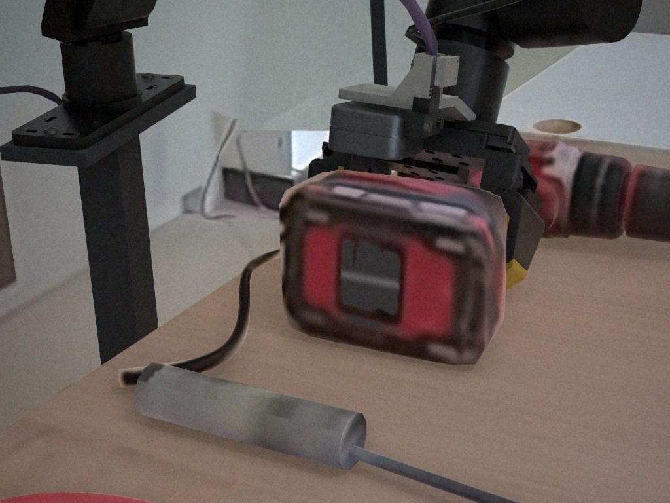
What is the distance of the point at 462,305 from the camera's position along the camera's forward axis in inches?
25.23

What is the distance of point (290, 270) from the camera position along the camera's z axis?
0.683 m

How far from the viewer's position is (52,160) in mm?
1026

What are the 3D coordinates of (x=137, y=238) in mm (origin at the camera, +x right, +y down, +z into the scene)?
(-180, -12, 1154)

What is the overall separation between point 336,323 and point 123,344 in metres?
0.539

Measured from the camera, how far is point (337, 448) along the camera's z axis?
561 millimetres

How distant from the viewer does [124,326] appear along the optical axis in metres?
1.172

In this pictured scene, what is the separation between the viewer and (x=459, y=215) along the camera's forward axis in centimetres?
62.9

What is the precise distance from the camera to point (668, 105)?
102.3 centimetres

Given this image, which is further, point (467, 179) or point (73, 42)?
point (73, 42)

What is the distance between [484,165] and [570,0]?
9.8 centimetres

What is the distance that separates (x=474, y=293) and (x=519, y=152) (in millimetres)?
111

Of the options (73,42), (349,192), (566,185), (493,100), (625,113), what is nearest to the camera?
(349,192)

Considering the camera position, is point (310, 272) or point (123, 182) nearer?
point (310, 272)

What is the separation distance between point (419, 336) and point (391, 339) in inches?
0.65

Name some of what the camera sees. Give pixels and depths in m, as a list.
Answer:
- screwdriver (205, 404): 0.594 m
- red cordless drill (398, 270): 0.652 m

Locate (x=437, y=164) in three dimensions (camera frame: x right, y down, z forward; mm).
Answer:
(61, -52, 749)

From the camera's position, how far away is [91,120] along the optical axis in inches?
41.89
